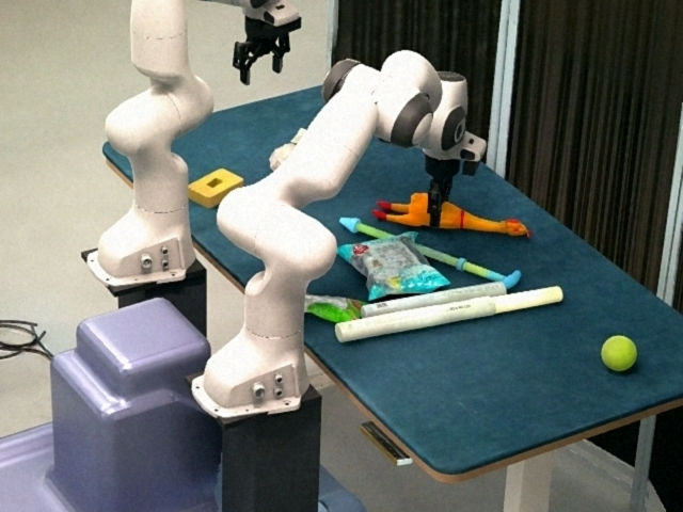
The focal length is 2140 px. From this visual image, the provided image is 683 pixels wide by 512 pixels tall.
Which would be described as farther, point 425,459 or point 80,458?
point 80,458

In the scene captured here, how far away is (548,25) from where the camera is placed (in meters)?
4.62

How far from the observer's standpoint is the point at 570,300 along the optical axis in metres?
4.36

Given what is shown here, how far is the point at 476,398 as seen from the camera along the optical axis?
405.2cm

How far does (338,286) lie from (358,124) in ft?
1.93

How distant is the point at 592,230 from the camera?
4736mm

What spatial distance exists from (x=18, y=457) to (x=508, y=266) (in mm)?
1088

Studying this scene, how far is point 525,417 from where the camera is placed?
4.00 m

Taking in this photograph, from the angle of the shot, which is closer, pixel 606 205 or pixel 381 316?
pixel 381 316

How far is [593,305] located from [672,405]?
32.4 centimetres

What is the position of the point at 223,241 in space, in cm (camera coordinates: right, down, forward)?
(-24.8, -3.0, 450.6)

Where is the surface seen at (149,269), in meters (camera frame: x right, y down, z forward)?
(-0.389, 0.027, 4.354)

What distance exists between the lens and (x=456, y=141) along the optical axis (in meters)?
4.36

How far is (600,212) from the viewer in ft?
15.41

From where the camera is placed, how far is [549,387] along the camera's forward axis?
4.09 m

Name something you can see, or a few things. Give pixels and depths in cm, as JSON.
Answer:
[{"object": "long white roll", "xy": [471, 312], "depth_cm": 426.1}, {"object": "yellow green ball", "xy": [613, 356], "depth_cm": 410.7}]

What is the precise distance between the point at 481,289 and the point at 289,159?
0.62m
